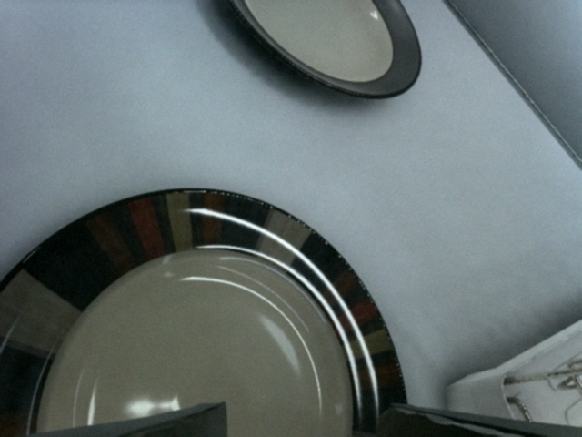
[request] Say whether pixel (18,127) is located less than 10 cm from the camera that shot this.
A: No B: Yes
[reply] A
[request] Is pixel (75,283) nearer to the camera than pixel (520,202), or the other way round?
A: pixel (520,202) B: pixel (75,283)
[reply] B
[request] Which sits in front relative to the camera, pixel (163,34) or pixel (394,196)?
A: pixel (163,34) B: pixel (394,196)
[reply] A
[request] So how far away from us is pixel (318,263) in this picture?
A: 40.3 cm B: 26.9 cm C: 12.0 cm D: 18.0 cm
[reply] B
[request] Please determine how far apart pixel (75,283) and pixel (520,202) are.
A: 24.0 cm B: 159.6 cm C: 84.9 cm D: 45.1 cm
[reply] D
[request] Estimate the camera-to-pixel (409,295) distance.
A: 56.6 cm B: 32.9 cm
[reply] B
